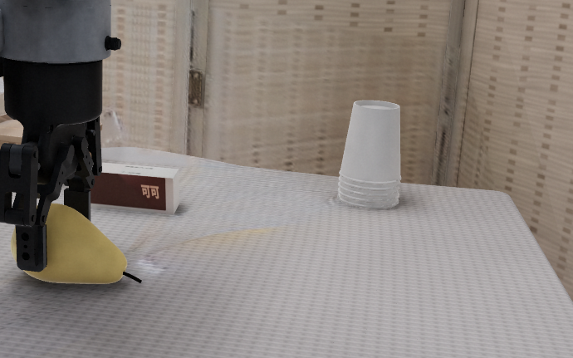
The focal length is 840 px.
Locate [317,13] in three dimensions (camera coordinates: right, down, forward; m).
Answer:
(0.046, -0.242, 1.227)

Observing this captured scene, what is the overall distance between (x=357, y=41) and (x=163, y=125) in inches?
12.50

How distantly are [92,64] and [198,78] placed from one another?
54.4 centimetres

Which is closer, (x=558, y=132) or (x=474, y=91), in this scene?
(x=558, y=132)

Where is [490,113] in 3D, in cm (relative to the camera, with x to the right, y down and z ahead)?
(31.2, -10.0, 128.3)

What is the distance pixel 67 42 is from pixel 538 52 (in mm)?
785

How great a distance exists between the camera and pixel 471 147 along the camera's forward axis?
1325 millimetres

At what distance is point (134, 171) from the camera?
2.886ft

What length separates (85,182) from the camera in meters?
0.719

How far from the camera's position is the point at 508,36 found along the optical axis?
1238mm

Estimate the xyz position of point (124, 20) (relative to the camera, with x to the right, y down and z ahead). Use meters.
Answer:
(-0.235, -0.231, 1.215)

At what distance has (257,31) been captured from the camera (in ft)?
3.938

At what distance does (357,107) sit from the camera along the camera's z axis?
0.930 metres

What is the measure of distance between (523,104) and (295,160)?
347 millimetres

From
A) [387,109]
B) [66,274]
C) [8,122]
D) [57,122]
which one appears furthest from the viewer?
[8,122]

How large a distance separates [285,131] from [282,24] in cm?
16.0

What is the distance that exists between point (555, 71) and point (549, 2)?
3.79 inches

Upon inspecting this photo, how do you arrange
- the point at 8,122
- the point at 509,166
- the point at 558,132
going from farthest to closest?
the point at 509,166 > the point at 558,132 > the point at 8,122

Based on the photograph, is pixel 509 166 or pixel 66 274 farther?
pixel 509 166

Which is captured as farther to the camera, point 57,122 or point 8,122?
point 8,122

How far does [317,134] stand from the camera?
128.1 centimetres

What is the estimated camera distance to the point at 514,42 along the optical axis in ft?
4.034

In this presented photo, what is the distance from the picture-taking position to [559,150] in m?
1.179
